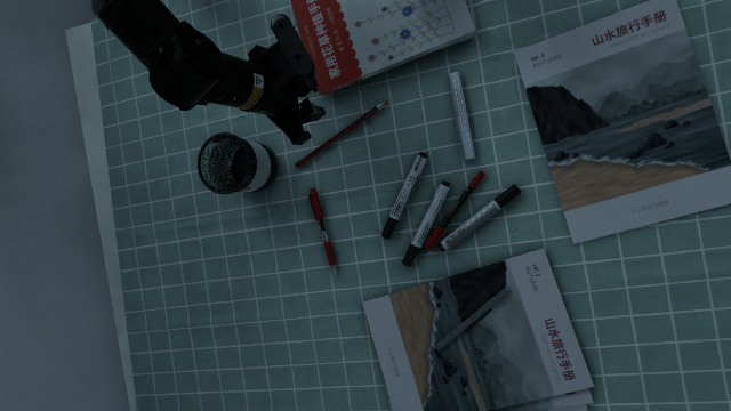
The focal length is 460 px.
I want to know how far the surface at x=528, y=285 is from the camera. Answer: 0.653 m.
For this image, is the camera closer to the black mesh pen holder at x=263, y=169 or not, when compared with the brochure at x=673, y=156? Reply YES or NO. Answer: NO.
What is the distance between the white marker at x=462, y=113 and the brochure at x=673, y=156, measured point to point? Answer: 0.280 m.
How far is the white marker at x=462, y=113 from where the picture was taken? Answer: 0.672 m.
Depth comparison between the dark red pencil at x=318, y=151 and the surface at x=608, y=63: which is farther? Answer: The dark red pencil at x=318, y=151.
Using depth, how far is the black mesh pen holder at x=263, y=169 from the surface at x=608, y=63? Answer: 0.517 m.
